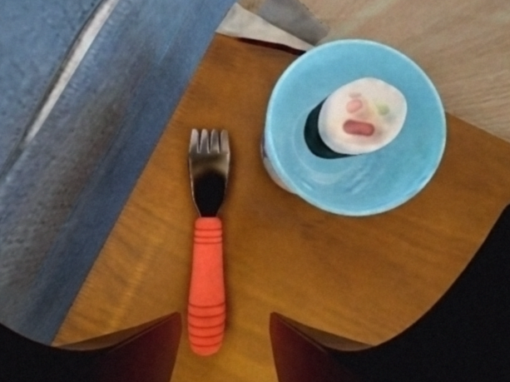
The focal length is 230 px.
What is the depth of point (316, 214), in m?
0.155
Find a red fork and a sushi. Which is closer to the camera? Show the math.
Red fork: at (208, 322), depth ≈ 13.4 cm
Sushi: at (346, 131), depth ≈ 9.1 cm
Depths: 9.1 < 13.4
Closer to the camera: sushi
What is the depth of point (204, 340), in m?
0.132
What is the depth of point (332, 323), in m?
0.150
